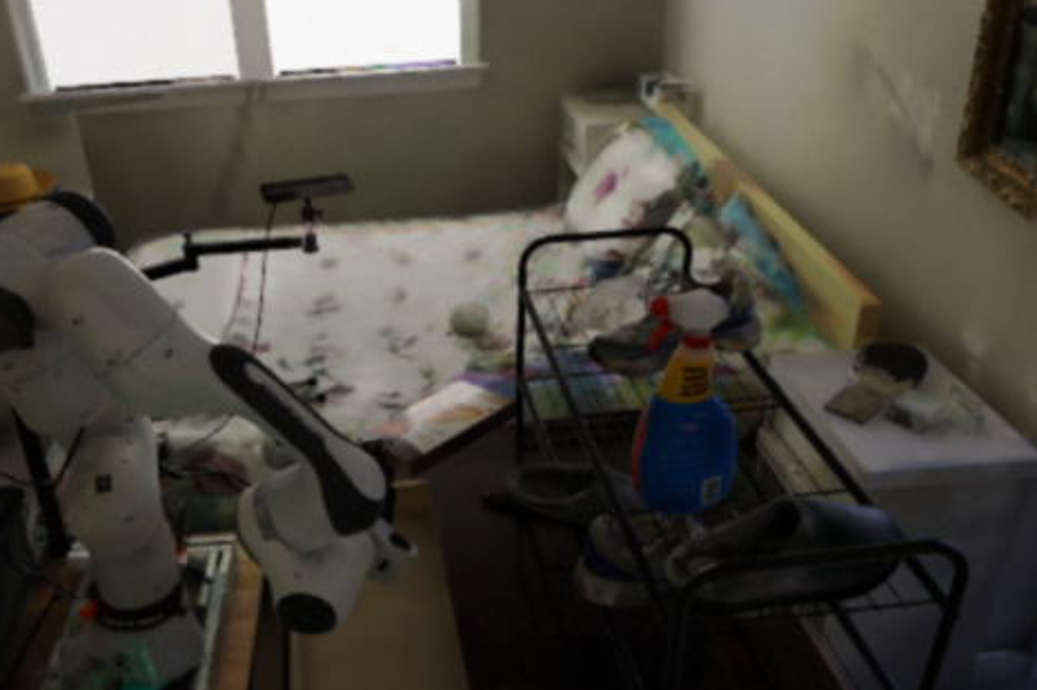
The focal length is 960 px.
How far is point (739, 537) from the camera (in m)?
1.030
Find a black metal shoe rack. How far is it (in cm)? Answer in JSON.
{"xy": [762, 564], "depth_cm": 91.3}
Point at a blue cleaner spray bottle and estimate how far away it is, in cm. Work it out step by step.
Position in the image: (666, 461)
Edges: (636, 428), (733, 428)
Apparent span = 733 - 636 = 97 px
Physical span ≈ 10.6 cm
Distance from the camera = focal length · physical span / apparent span = 960 · 10.6 / 97 = 104.9 cm
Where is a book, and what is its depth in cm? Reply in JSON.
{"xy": [430, 430], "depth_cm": 136.9}
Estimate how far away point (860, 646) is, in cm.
115.5
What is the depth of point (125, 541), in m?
1.161
